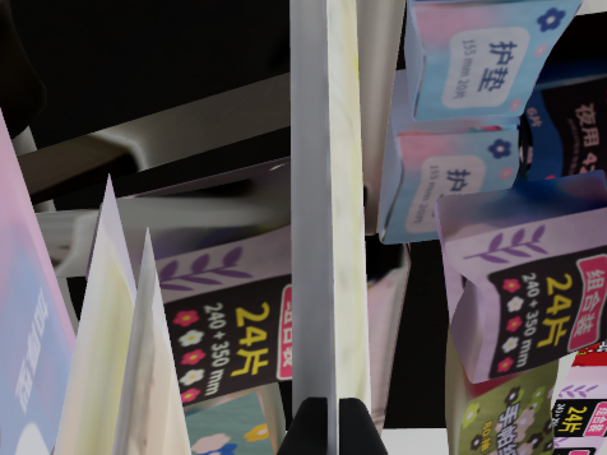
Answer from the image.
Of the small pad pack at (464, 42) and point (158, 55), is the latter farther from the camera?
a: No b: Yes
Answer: b
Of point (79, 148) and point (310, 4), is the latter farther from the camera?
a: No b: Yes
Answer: a
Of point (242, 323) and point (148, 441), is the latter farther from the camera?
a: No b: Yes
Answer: a
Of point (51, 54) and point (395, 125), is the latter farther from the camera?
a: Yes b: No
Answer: b
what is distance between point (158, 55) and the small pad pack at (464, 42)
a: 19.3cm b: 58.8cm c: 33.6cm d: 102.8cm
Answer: b
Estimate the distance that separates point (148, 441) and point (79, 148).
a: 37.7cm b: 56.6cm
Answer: b
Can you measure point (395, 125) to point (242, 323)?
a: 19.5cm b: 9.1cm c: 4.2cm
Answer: a
